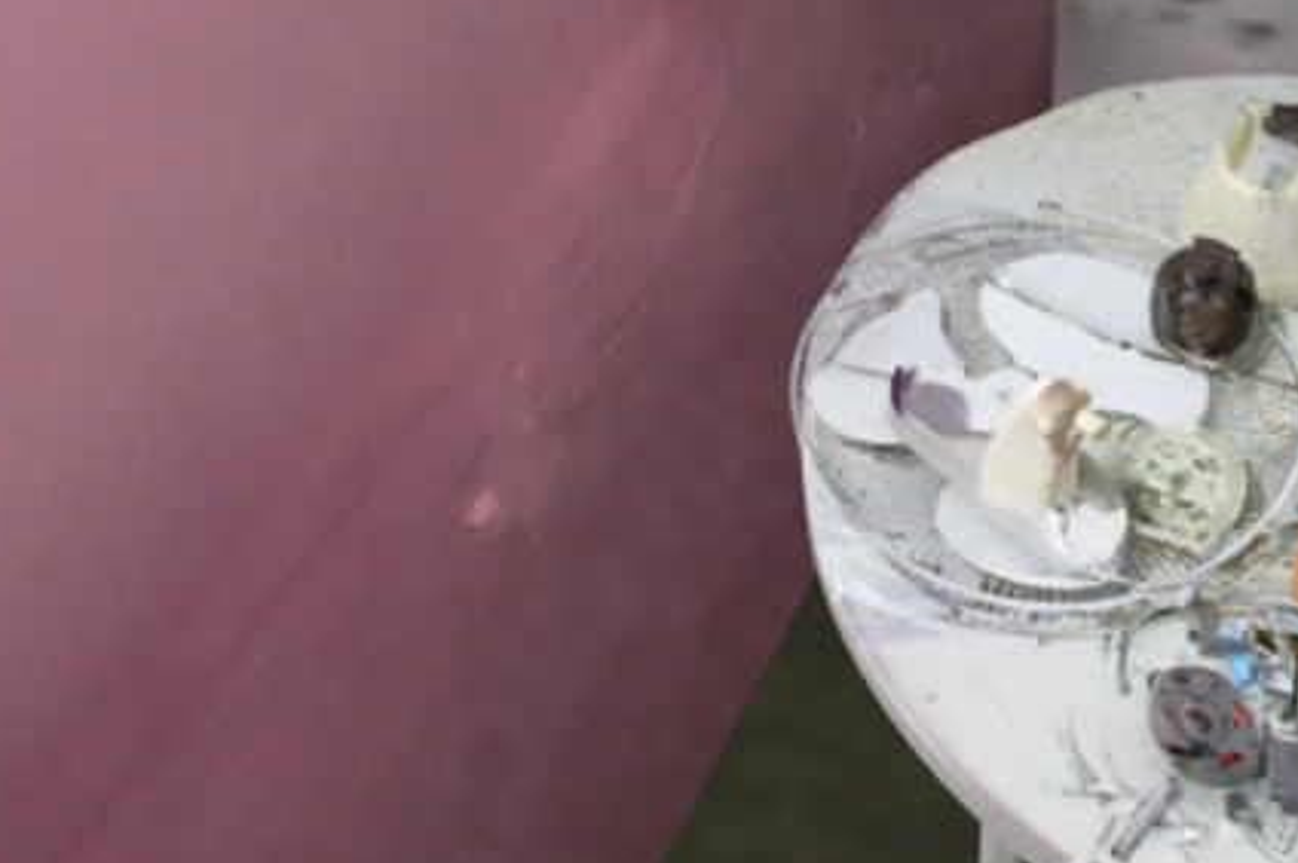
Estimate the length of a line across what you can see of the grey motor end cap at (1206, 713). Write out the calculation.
Physical size ≈ 9.0 cm
Edges: (1206, 667), (1206, 786)
Size in the image = 786 − 667 = 119 px
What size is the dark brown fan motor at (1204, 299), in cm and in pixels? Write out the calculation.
Physical size ≈ 11.5 cm
Edges: (1200, 354), (1210, 238)
Size in the image = √((1210 − 1200)² + (354 − 238)²) = 116 px
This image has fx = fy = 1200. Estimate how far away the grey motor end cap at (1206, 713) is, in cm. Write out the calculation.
Depth = focal length × physical size / size in the image = 1200 × 9.0 / 119 = 90.8 cm
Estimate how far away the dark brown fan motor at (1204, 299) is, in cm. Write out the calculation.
Depth = focal length × physical size / size in the image = 1200 × 11.5 / 116 = 119.0 cm
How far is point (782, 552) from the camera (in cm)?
184.2
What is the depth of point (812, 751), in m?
1.800
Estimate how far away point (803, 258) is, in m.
1.632
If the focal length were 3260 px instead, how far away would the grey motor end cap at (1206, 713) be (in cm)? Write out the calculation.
Depth = focal length × physical size / size in the image = 3260 × 9.0 / 119 = 246.6 cm
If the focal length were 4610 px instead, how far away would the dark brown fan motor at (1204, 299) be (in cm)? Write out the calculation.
Depth = focal length × physical size / size in the image = 4610 × 11.5 / 116 = 457.0 cm
